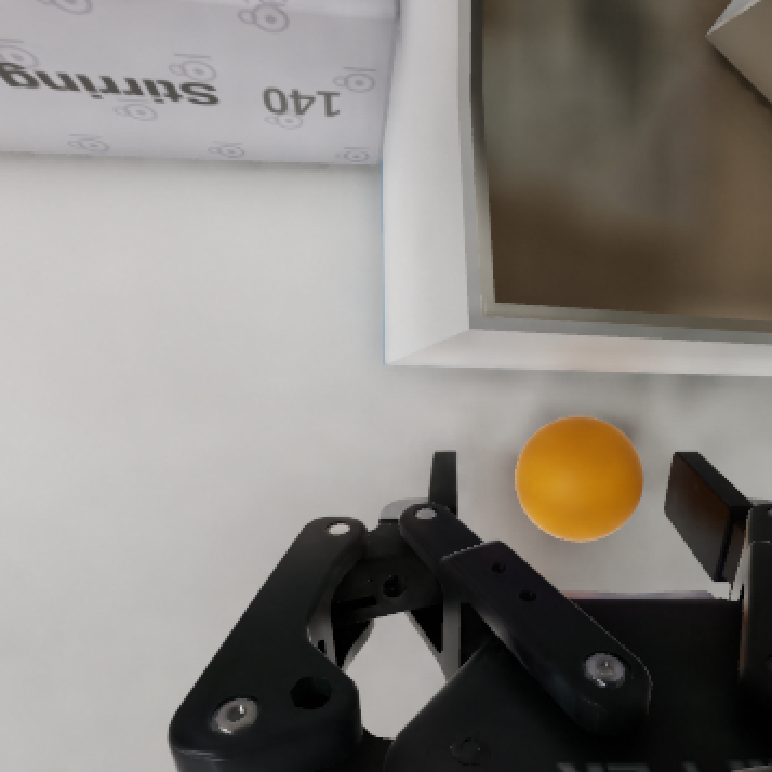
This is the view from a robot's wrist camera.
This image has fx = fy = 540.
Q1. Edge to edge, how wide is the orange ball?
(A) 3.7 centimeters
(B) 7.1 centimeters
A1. A

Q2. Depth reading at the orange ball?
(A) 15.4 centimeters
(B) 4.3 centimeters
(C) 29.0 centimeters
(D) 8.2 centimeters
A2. A

